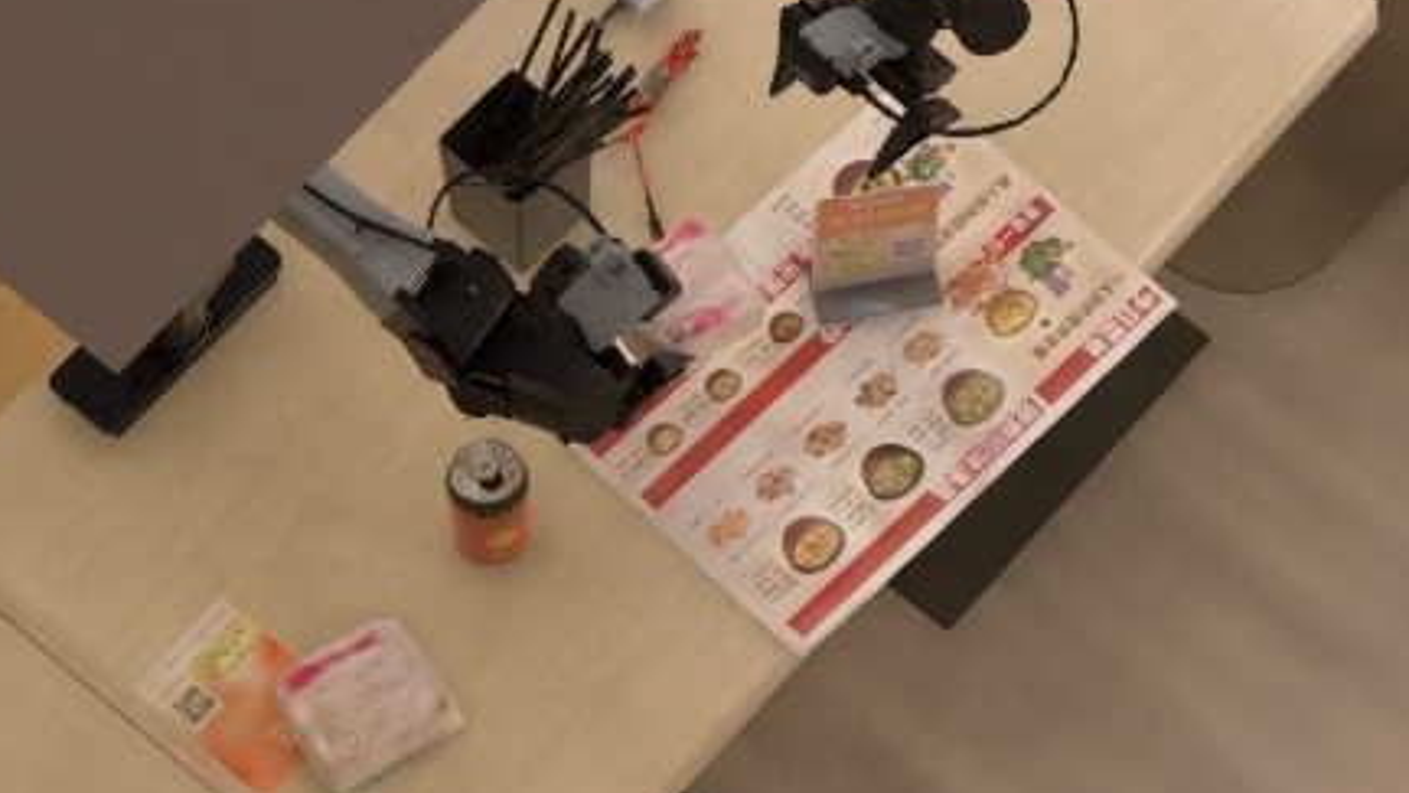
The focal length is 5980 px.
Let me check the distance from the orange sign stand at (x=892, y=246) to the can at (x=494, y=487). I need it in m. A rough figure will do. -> Looks like 0.4m.
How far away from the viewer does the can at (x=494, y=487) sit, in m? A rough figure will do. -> That's 4.5m.
